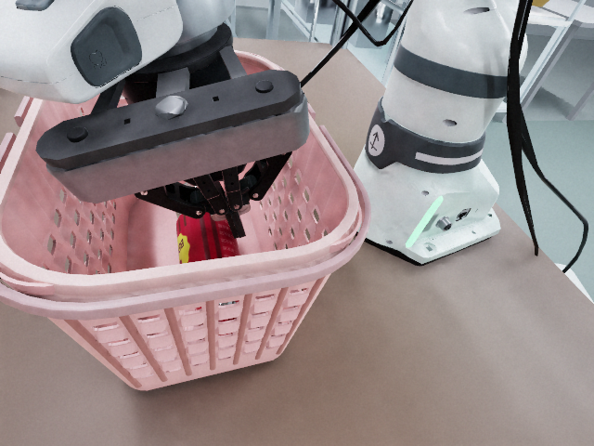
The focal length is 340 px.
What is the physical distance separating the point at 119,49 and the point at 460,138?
0.972 feet

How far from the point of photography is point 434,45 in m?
0.286

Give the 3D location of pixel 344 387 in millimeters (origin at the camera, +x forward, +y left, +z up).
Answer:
(297, -42, -143)

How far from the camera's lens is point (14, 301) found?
135 millimetres

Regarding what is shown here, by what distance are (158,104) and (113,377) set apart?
0.233 metres

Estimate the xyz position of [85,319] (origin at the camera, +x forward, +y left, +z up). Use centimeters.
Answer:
(14.0, 8.6, -3.9)

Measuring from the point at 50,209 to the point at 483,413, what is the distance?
0.372 metres

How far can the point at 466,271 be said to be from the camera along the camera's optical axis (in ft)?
1.367

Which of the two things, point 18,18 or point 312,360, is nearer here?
point 18,18

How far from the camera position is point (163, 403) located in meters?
0.268

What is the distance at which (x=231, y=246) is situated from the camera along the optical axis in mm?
321

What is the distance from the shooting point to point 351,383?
301mm

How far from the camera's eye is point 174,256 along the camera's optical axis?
1.199ft

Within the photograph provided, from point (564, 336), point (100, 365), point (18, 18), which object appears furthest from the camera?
point (564, 336)

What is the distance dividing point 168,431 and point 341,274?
0.218 metres

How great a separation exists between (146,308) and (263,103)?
0.102m

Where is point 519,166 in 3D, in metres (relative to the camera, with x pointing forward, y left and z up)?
(0.334, -0.217, 0.055)

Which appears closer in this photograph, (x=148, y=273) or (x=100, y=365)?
(x=148, y=273)

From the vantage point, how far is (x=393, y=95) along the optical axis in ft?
1.108

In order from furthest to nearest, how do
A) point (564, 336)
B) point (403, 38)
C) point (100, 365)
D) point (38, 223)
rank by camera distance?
point (564, 336)
point (403, 38)
point (100, 365)
point (38, 223)

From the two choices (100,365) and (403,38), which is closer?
(100,365)

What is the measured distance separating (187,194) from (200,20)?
16.0 centimetres

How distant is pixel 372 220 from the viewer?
40.9 centimetres
